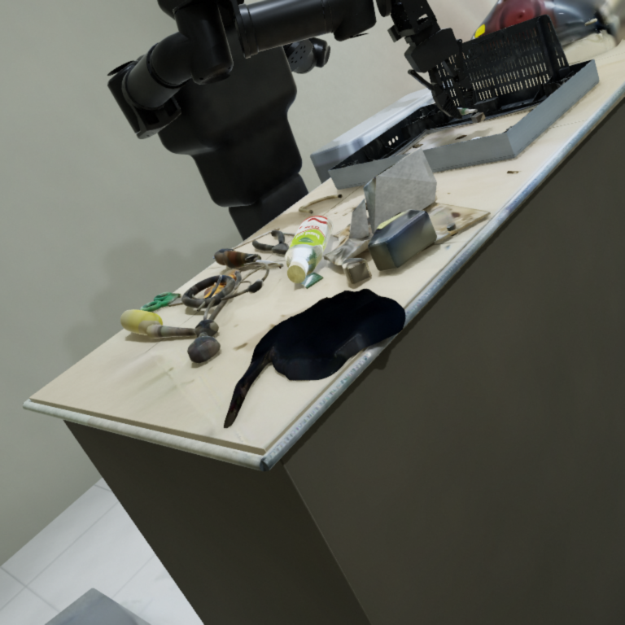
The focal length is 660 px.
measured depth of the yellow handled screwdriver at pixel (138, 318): 983 millimeters.
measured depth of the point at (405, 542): 738 millimeters.
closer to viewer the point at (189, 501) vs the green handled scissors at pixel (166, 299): The point at (189, 501).
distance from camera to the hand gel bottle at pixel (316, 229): 998 millimeters.
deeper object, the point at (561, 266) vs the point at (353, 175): The point at (353, 175).
